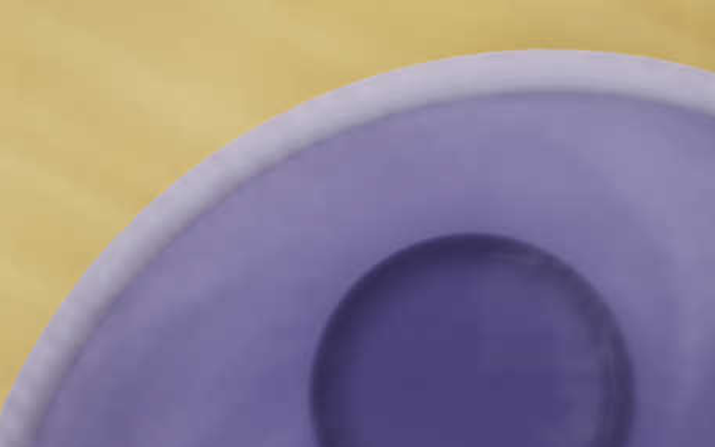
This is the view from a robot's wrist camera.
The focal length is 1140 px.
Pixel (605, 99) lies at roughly 3.0 in from the camera.
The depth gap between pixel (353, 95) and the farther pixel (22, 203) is 4.3 in.
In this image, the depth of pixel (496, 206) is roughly 6.1 in.
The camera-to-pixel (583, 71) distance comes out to 2.9 in.
